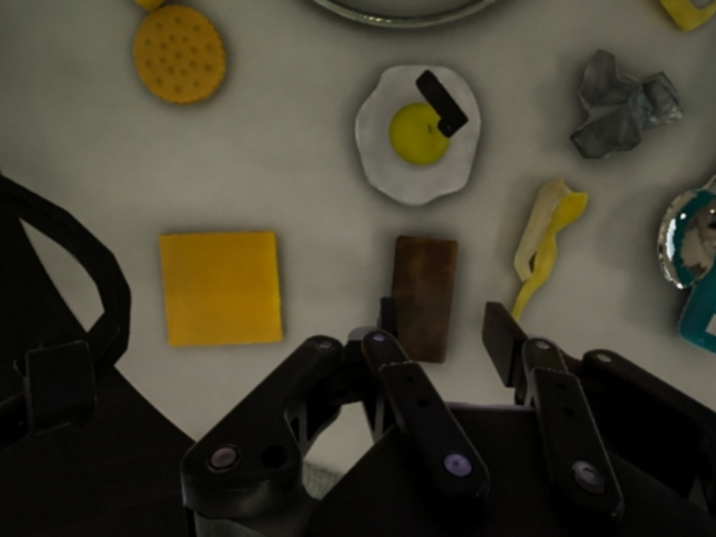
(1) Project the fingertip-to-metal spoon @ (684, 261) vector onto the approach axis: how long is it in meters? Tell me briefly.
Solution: About 0.018 metres along the axis.
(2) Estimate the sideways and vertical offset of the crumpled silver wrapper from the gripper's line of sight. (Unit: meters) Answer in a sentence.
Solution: The offset is 0.081 metres right and 0.099 metres up.
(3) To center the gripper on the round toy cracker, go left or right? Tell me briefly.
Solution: My answer: left.
